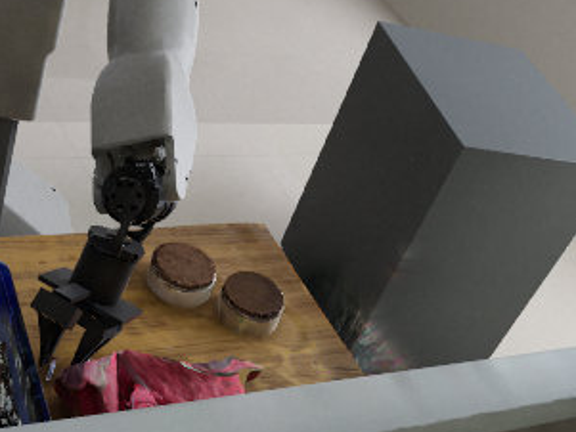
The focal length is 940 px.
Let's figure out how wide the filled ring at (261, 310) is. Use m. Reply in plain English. 0.084 metres, roughly.
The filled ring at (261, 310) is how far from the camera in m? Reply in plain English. 1.166 metres.
